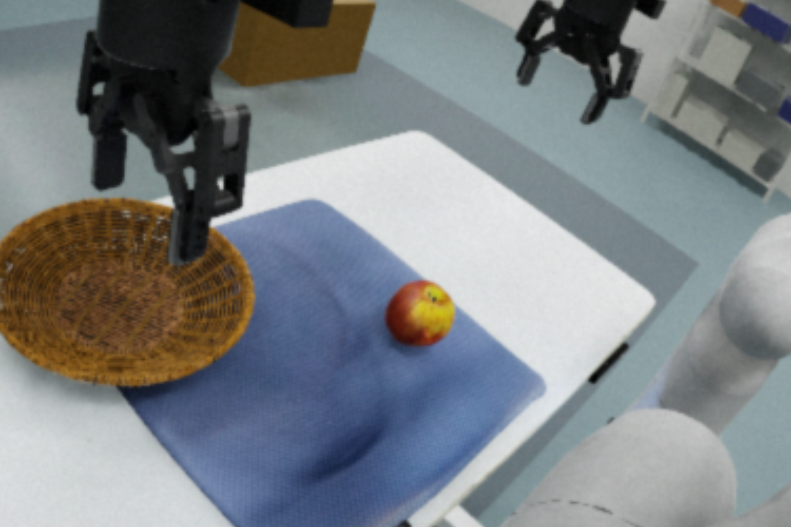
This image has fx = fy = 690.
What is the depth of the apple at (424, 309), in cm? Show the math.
True span ~ 7.9 cm
Edge pixels: (395, 339), (444, 290)
Span in the image = sqrt((444 - 395)**2 + (339 - 290)**2) = 69 px
Distance from the camera = focal length * true span / span in the image = 690 * 7.9 / 69 = 79.0 cm
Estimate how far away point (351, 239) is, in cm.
93.0
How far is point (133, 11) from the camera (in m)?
0.301
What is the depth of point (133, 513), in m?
0.535
